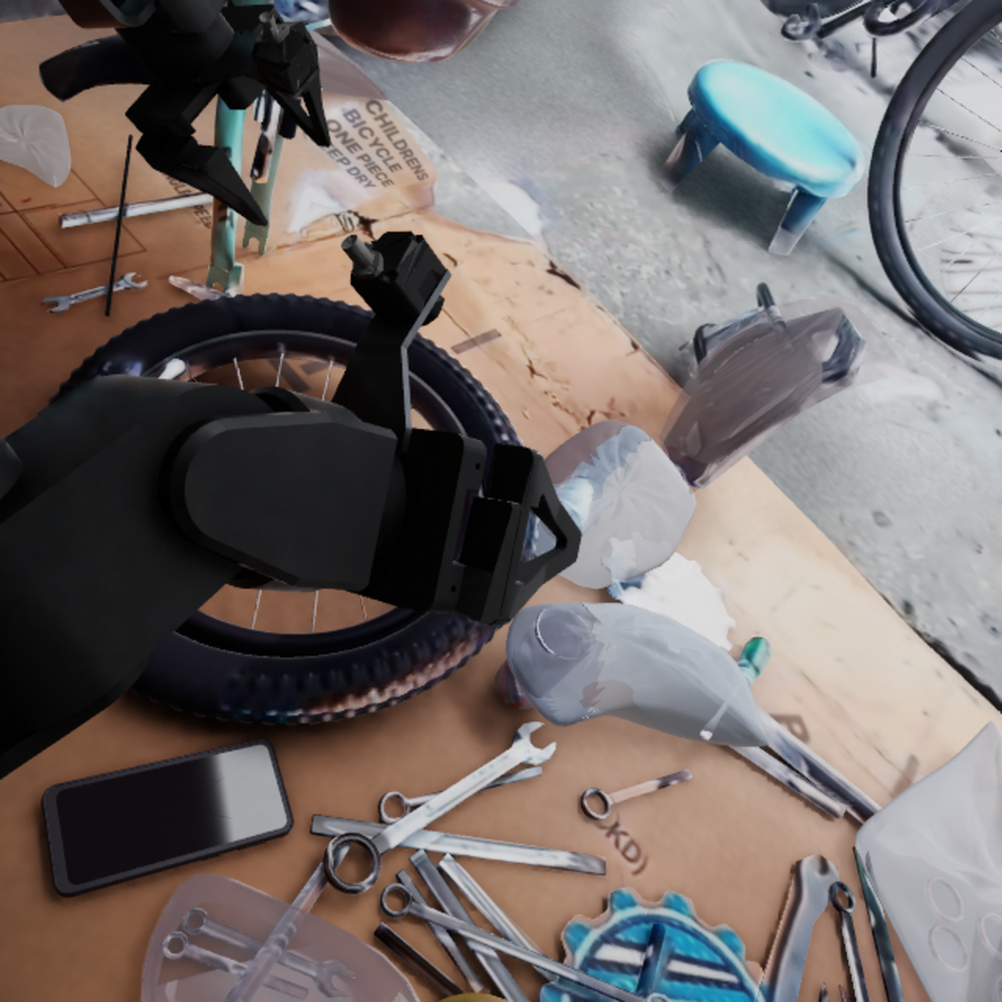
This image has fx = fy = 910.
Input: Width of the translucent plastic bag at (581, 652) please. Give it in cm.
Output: 10.5 cm
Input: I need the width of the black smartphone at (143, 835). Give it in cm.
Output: 7.7 cm
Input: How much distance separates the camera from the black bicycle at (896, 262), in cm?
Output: 154.2 cm
